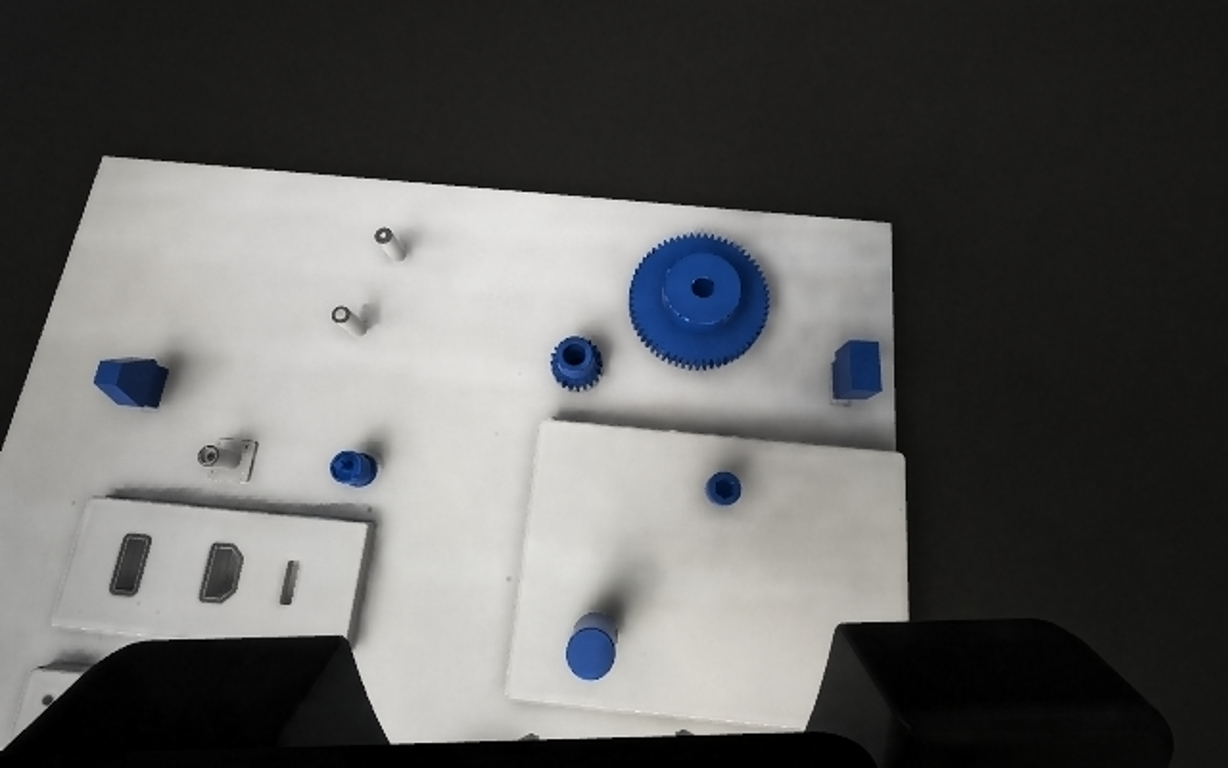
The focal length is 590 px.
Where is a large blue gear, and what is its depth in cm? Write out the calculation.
Location: (726, 310)
Endpoints: (629, 301), (769, 301)
Size in pixels = 769 - 629 = 140 px
True size ≈ 6.2 cm
Distance = focal length · true size / size in pixels = 590 · 6.2 / 140 = 26.1 cm
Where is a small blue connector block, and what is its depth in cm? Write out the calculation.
Location: (133, 373)
Endpoints: (127, 404), (133, 357)
Size in pixels = √((133 - 127)² + (404 - 357)²) = 47 px
True size ≈ 2.0 cm
Distance = focal length · true size / size in pixels = 590 · 2.0 / 47 = 25.1 cm
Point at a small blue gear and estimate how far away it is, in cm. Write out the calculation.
Location: (565, 352)
Endpoints: (576, 336), (576, 389)
Size in pixels = 389 - 336 = 53 px
True size ≈ 2.3 cm
Distance = focal length · true size / size in pixels = 590 · 2.3 / 53 = 25.6 cm
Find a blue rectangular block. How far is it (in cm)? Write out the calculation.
Location: (849, 371)
Endpoints: (854, 339), (858, 398)
Size in pixels = √((858 - 854)² + (398 - 339)²) = 59 px
True size ≈ 2.4 cm
Distance = focal length · true size / size in pixels = 590 · 2.4 / 59 = 24.0 cm
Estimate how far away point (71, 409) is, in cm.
26.0
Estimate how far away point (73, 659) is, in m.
0.236
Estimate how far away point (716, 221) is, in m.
0.282
